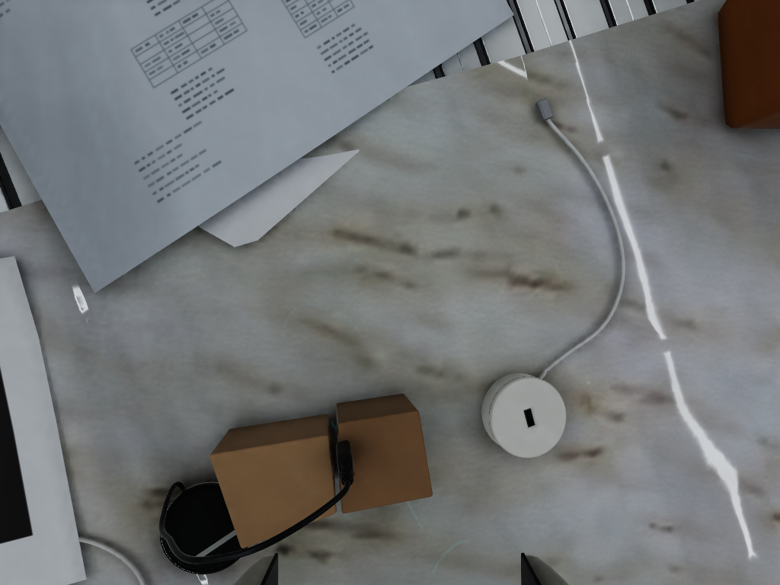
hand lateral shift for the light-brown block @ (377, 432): Left: 0.5 inches.
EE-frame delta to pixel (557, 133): Right: 5.2 inches; up: 9.6 inches; forward: 6.0 inches.
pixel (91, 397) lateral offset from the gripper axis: Left: 8.2 inches.
